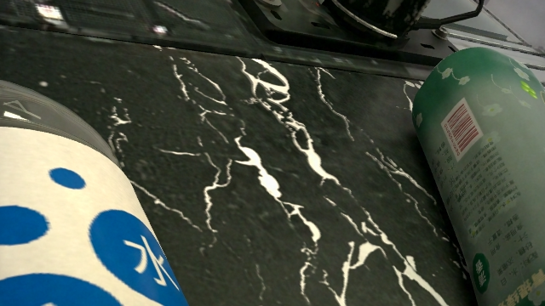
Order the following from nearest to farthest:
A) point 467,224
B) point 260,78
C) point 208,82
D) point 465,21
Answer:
point 467,224, point 208,82, point 260,78, point 465,21

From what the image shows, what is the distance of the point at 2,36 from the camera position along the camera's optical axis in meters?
0.222

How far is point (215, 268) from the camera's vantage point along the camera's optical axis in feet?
0.593

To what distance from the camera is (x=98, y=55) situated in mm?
240

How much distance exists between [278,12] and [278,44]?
0.083ft

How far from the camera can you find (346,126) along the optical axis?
289mm

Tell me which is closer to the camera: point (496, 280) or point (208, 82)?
point (496, 280)

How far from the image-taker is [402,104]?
339 millimetres

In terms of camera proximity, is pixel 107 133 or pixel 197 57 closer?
pixel 107 133

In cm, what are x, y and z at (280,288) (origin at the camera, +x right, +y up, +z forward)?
(0.3, -4.6, 18.6)

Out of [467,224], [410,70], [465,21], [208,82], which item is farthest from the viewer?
[465,21]

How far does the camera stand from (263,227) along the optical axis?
205 millimetres

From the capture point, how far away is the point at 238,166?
0.739 ft

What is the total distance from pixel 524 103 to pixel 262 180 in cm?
12.4

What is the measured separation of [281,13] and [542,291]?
8.95 inches

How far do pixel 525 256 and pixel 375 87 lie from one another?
170 mm

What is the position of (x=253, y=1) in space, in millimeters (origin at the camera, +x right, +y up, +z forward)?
(-12, 93, 341)

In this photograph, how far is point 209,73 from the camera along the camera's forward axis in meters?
0.269

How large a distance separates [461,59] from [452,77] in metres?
0.013

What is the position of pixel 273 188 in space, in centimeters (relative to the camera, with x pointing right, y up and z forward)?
(0.1, -1.4, 22.5)

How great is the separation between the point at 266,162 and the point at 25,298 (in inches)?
6.71

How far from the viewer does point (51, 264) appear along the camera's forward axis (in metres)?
0.073

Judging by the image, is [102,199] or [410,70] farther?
[410,70]
